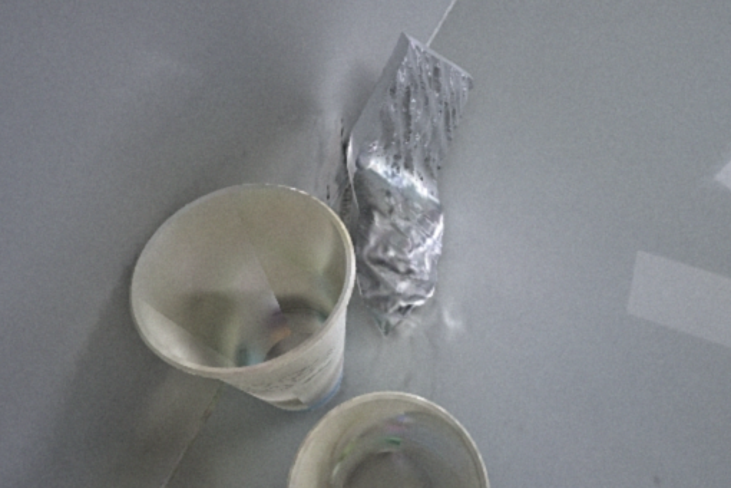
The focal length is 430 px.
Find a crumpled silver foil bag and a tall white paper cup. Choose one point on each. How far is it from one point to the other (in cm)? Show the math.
Crumpled silver foil bag: at (427, 109), depth ≈ 31.7 cm
Tall white paper cup: at (232, 260), depth ≈ 22.8 cm
Difference in the image plane ≈ 16.3 cm
Depth difference = 31.7 - 22.8 = 8.9 cm
Distance = √(difference in the image plane² + depth difference²) = √(16.3² + 8.9²) = 18.6 cm
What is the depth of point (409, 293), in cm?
31.0
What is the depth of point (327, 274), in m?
0.231
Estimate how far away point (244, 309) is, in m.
0.257
